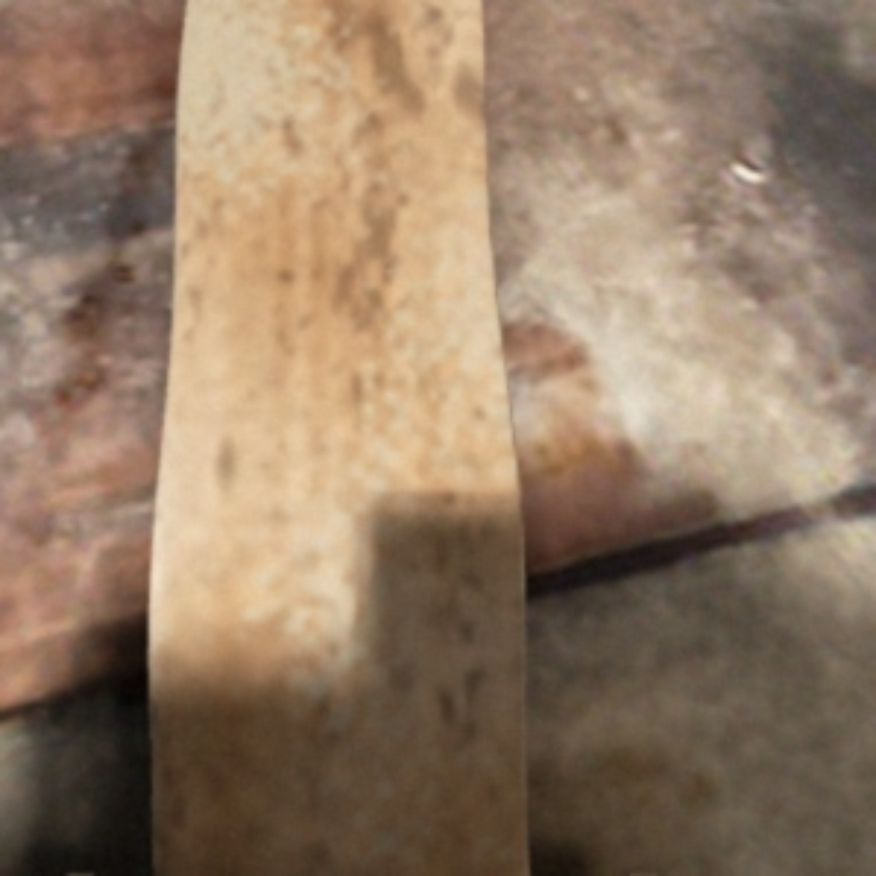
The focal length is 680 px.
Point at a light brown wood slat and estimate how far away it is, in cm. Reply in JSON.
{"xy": [291, 628], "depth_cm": 11.6}
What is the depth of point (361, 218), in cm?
13.2
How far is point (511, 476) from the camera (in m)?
0.123
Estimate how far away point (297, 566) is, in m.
0.118
